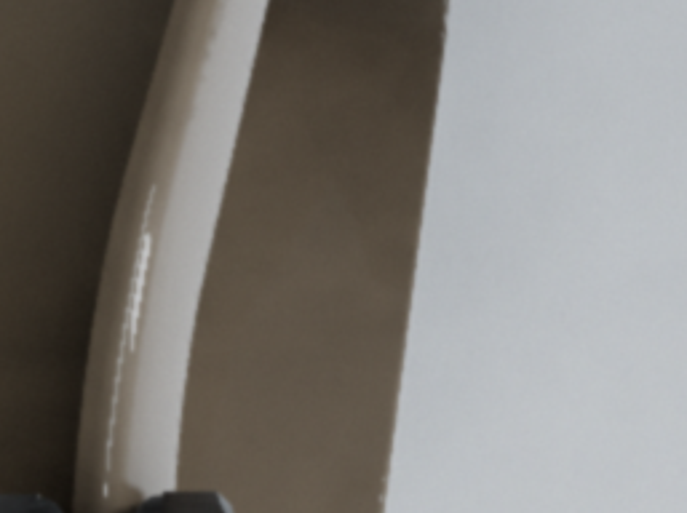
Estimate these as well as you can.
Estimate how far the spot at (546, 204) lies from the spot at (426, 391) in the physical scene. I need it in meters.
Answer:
0.086m
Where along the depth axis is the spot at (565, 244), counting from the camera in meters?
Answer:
0.500m
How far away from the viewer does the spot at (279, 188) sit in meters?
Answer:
0.383m
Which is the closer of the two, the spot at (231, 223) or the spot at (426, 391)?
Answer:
The spot at (231, 223)
